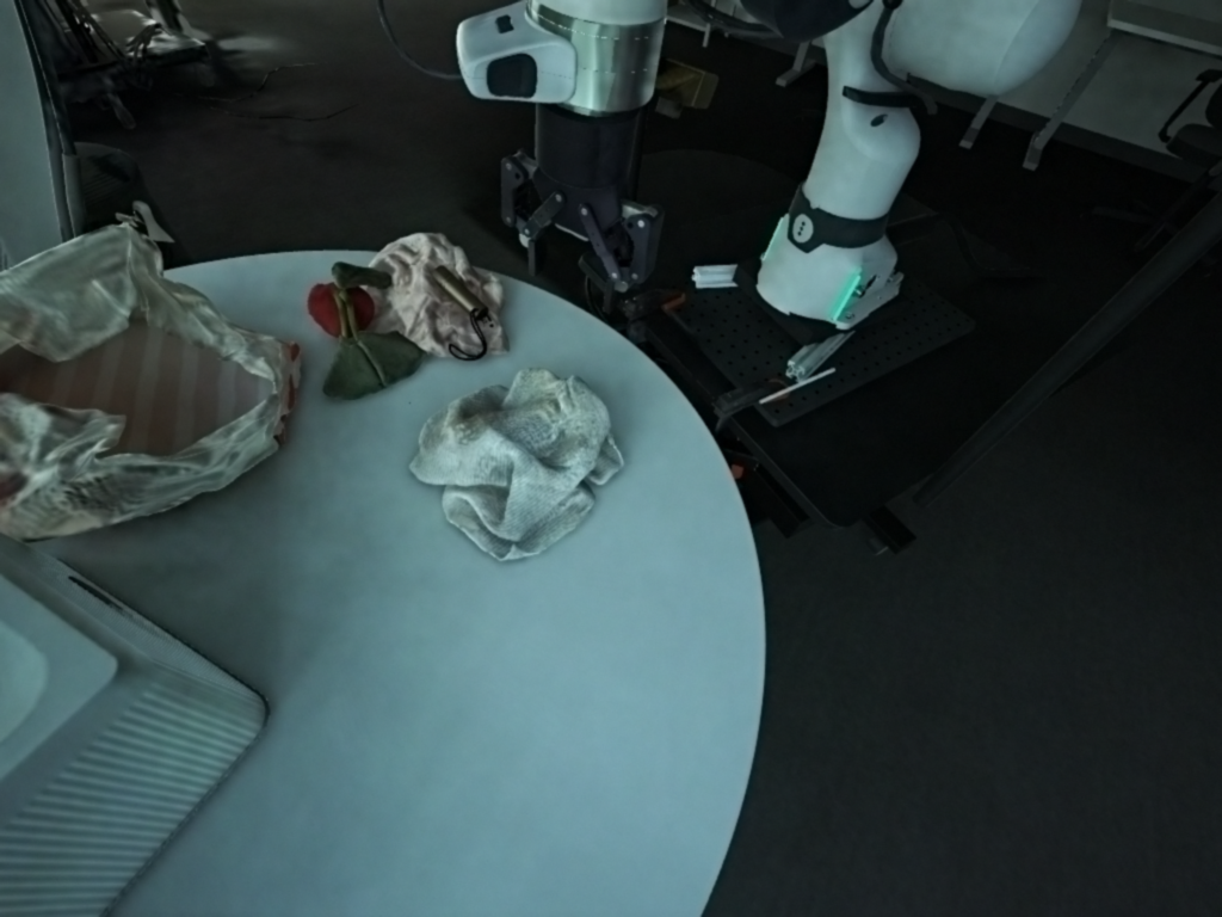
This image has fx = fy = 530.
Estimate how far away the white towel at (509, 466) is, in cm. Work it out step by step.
Physical size: about 20.8 cm
Edge pixels: (445, 515), (600, 399)
Apparent size = sqrt((600 - 445)^2 + (515 - 399)^2) = 194 px
Depth = focal length * physical size / apparent size = 530 * 20.8 / 194 = 56.8 cm
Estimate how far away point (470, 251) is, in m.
2.128
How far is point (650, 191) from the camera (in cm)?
141.1
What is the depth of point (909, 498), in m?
1.608
